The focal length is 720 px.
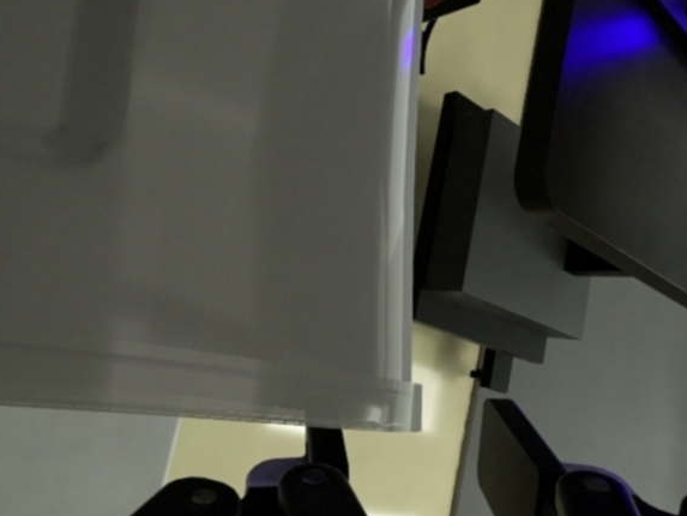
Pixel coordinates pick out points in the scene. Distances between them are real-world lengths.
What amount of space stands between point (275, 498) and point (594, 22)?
384 millimetres

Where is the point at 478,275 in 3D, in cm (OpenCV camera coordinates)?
(24.8, 3.4, 135.8)

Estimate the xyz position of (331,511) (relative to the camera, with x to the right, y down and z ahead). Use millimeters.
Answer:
(-2, 40, 111)

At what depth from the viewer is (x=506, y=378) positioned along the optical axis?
5.324ft

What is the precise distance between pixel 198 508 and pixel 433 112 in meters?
1.569

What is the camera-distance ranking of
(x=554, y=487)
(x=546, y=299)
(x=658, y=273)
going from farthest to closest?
1. (x=546, y=299)
2. (x=658, y=273)
3. (x=554, y=487)

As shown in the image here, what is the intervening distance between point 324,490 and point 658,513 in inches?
2.31

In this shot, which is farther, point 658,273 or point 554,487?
point 658,273

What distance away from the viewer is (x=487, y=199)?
1.377 metres

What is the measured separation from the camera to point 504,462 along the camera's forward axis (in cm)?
15.3

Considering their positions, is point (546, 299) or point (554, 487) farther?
point (546, 299)

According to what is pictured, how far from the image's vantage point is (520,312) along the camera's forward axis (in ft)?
4.749

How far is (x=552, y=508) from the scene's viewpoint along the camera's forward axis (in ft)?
0.424

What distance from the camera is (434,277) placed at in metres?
1.377

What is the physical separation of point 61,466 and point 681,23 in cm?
45.7

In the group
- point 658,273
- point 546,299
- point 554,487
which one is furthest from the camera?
point 546,299

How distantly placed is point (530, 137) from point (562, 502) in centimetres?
31.1

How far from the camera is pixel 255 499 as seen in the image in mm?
124

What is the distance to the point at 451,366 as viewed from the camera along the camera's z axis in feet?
5.435

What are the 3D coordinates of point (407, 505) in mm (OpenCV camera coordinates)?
(134, 535, 1551)

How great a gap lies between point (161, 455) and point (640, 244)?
35.2 cm

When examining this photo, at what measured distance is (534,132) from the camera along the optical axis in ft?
1.327
